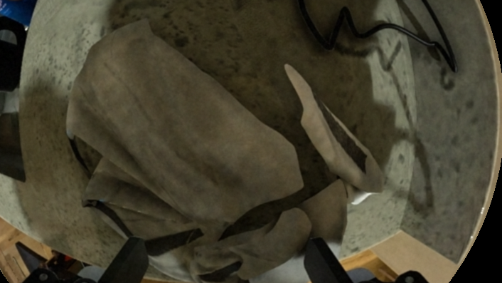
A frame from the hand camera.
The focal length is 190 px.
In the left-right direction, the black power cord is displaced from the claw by 9.1 centimeters to the right.
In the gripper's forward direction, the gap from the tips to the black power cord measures 2.5 centimeters.
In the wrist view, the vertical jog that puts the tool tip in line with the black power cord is 15.3 centimeters up.
